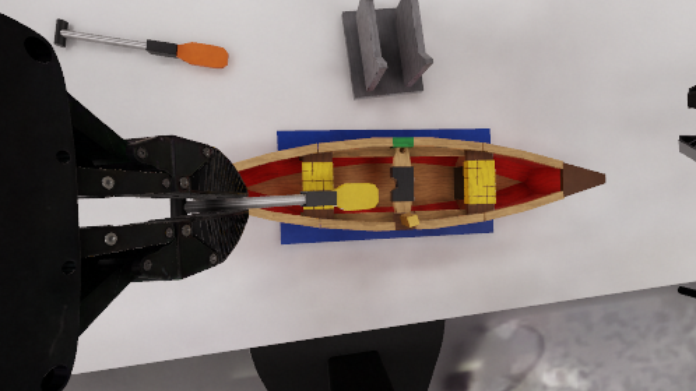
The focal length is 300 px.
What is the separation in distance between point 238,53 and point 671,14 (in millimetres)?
577

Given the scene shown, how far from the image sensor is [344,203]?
0.842 ft

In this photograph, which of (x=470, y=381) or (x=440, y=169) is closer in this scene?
(x=440, y=169)

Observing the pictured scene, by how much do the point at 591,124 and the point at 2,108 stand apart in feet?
1.691

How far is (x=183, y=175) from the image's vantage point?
12.8cm

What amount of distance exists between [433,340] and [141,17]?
949 mm

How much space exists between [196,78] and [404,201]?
26.5 centimetres

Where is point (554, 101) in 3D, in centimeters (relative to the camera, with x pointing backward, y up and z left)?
(-38.2, 12.2, -26.6)

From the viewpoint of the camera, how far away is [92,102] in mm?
315

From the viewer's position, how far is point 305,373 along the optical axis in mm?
821

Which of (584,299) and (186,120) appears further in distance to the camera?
(584,299)

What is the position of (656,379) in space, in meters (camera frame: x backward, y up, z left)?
(-1.280, -0.789, -1.323)

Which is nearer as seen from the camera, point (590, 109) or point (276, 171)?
point (276, 171)

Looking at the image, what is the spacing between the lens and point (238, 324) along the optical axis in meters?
0.336

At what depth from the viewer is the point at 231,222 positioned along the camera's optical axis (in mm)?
167

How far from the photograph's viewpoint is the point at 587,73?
38.7 cm

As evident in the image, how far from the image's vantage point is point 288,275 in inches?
13.47
